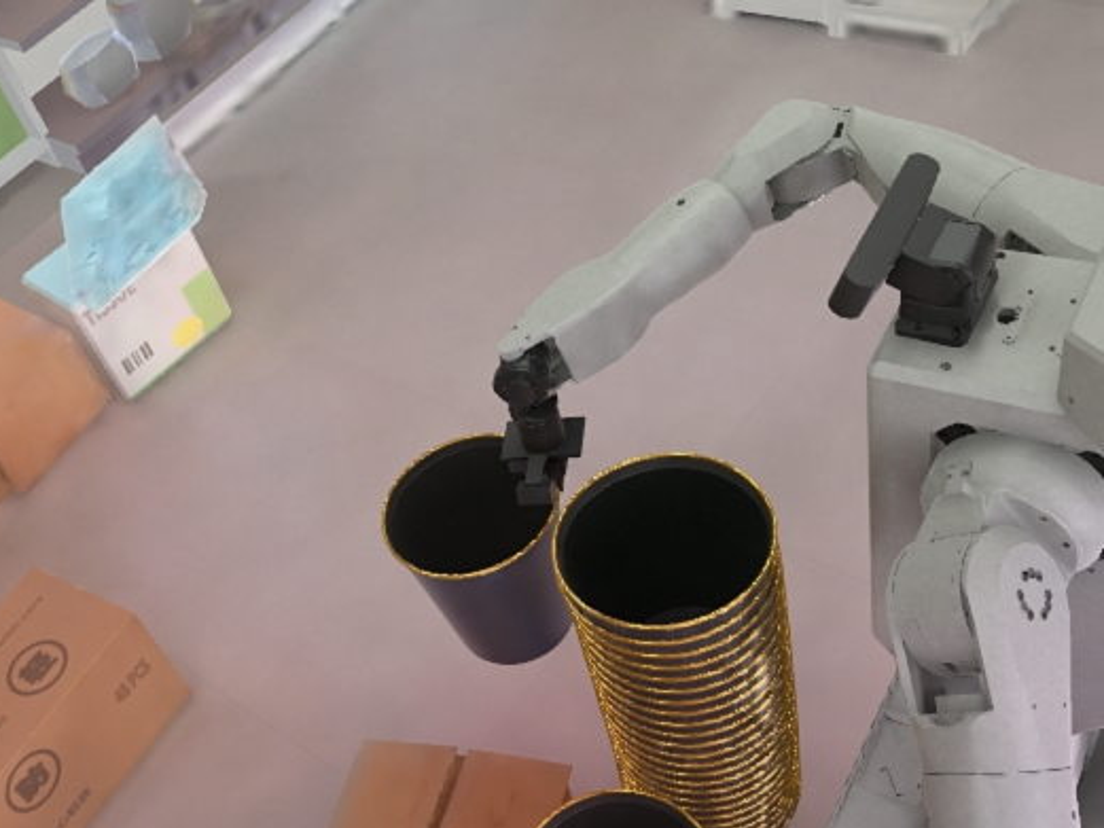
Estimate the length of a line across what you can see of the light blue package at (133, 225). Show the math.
Real size ≈ 23.5 cm
Edge pixels: (87, 175), (160, 255)
Size in pixels = √((160 - 87)² + (255 - 175)²) = 108 px
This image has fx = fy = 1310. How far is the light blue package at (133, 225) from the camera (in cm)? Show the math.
Distance = focal length · real size / size in pixels = 1310 · 23.5 / 108 = 285.0 cm
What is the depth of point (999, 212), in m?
1.340
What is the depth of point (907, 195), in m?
1.133
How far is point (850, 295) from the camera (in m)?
1.093
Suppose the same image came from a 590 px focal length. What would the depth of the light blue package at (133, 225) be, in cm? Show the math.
Distance = focal length · real size / size in pixels = 590 · 23.5 / 108 = 128.4 cm
